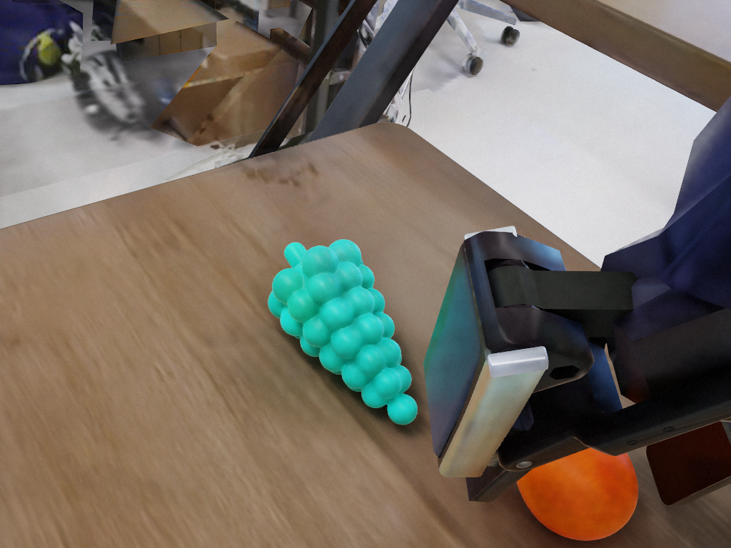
What's the camera depth reading for the spot at pixel 692,38?
20.9 cm
I need to know which of the spot at pixel 632,249 and the spot at pixel 726,43 is farther from the camera.
the spot at pixel 726,43
Tell me the distance between the camera and the spot at pixel 461,97.
202.4 cm
Depth estimate for the spot at pixel 344,359, please.
22.6 cm
What distance separates the spot at pixel 386,66 from the camera?
38.2 cm
Distance between the spot at pixel 386,66 and the spot at pixel 570,16 please
16.7 cm
